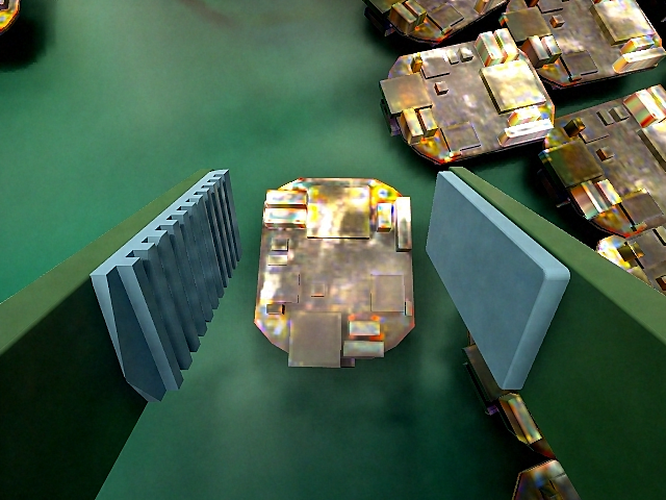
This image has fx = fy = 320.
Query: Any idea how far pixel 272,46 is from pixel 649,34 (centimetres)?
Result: About 15.2 centimetres.
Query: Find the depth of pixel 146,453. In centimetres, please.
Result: It's 9.8 centimetres away.
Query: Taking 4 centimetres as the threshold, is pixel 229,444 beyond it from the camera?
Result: yes
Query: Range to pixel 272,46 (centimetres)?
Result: Approximately 14.2 centimetres.
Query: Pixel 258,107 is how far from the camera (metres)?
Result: It's 0.133 metres away.
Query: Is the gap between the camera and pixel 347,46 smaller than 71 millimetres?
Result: no
